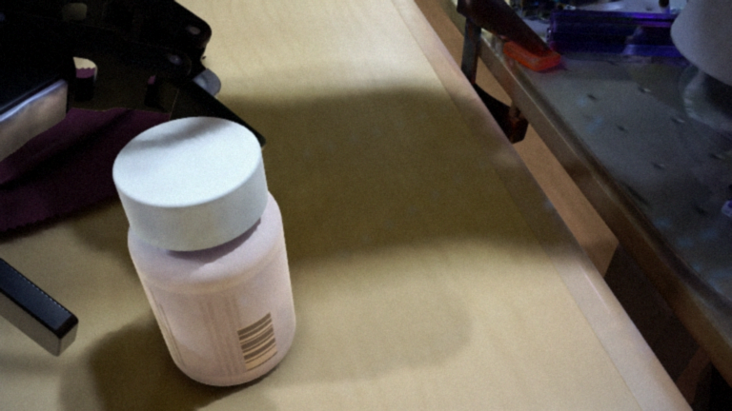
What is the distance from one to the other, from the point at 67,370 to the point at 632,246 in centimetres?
29.7

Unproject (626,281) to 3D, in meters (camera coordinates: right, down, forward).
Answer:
(0.255, 0.074, 0.571)

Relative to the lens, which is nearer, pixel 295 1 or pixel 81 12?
pixel 81 12

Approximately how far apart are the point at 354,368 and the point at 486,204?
0.12 m

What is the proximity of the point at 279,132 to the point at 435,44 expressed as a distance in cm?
14.9

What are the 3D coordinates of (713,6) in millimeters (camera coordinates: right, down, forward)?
(207, -119, 347)

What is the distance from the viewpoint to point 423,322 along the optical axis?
0.792 ft

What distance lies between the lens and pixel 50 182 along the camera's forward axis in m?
0.31

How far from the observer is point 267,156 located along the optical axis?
32.4cm

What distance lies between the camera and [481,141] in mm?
334

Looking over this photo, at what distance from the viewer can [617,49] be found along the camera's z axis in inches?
17.90

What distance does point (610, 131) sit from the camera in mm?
382

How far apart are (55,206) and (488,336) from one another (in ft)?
0.71

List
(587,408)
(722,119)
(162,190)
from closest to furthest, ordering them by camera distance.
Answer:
(162,190) → (587,408) → (722,119)

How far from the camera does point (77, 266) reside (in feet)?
0.87

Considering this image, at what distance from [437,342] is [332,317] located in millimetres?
44

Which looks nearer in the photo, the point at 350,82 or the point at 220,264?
the point at 220,264

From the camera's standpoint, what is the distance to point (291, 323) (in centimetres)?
22.5

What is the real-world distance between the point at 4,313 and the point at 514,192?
0.23 metres

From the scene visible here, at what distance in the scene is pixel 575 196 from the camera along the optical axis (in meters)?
1.45

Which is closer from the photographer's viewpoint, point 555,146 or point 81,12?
point 81,12

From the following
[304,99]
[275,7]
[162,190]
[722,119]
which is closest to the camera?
[162,190]

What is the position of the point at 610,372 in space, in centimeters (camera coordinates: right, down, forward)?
(9.4, 6.4, 22.4)
